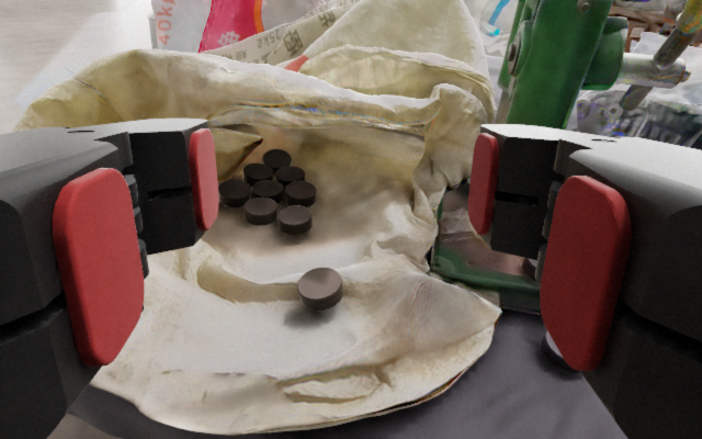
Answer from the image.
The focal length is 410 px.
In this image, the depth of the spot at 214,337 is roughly 28.2 cm.
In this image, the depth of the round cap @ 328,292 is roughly 29.3 cm.
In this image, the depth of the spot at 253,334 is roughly 28.8 cm.
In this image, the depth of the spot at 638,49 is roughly 60.9 cm.
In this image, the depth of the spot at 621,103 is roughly 34.6 cm.
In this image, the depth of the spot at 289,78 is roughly 36.0 cm.
